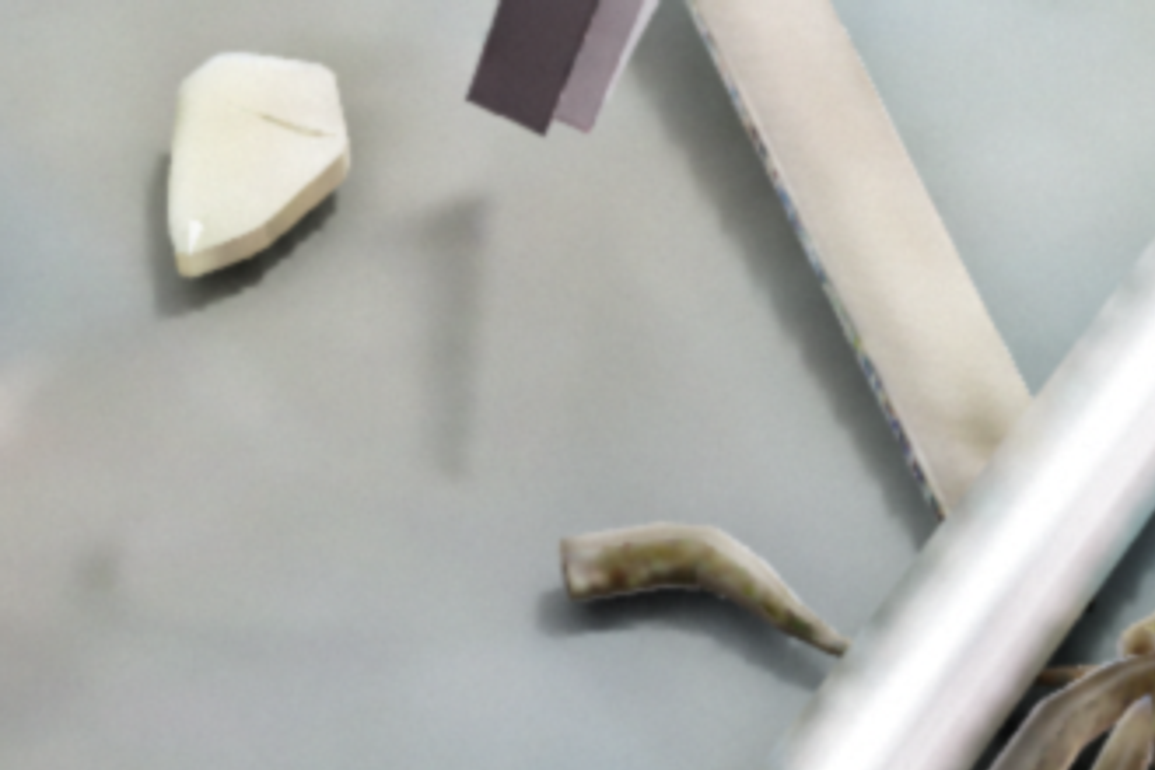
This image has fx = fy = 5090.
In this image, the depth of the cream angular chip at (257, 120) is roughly 48 centimetres.
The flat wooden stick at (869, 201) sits 48 centimetres from the camera.
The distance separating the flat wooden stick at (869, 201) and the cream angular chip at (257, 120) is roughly 6 centimetres.
